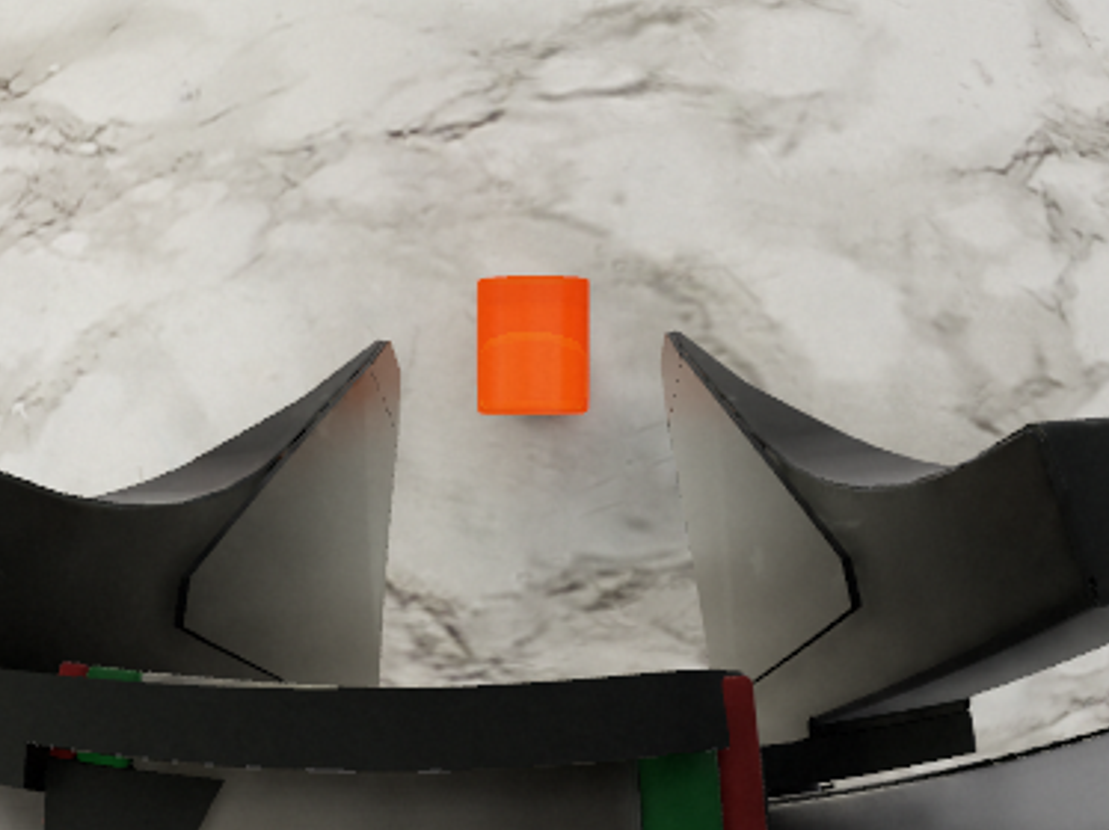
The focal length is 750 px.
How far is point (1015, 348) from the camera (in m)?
0.181
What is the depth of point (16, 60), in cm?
18.2
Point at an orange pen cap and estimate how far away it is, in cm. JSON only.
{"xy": [532, 380], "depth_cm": 16.6}
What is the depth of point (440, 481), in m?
0.181
